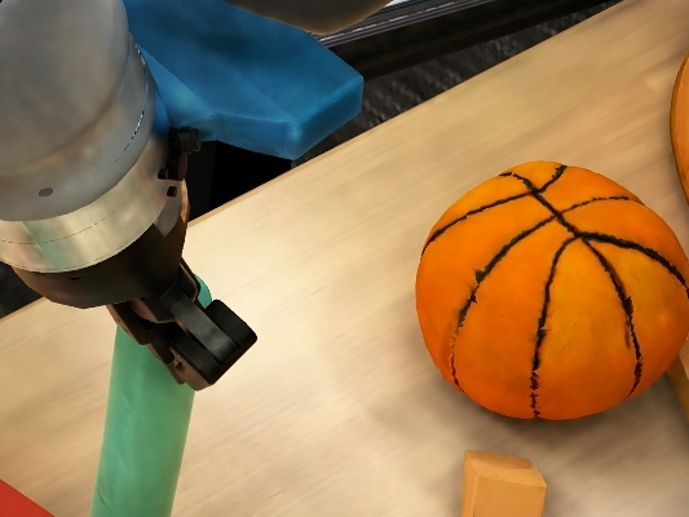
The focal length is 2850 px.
**Question:** Point x=292, y=491 is how far from the orange ball at pixel x=495, y=279?
**Answer:** ~0.15 meters

**Question:** Point x=190, y=352 is how far from point x=222, y=420?
**Answer:** ~0.36 meters

**Question:** Point x=270, y=93 is how far from point x=613, y=441?
**Answer:** ~0.49 meters

**Question:** Point x=172, y=12 is how far from point x=612, y=380?
**Answer:** ~0.43 meters

**Question:** Quick one: depth of point x=270, y=93?
**Answer:** ~1.05 meters

**Question:** Please report the distance between the lens and point x=613, y=441.
**Answer:** ~1.48 meters

**Question:** Please report the distance between the lens and the orange ball at pixel x=495, y=279.
**Answer:** ~1.42 meters

**Question:** What depth does the camera see point x=172, y=12 at?
**Answer:** ~1.07 meters

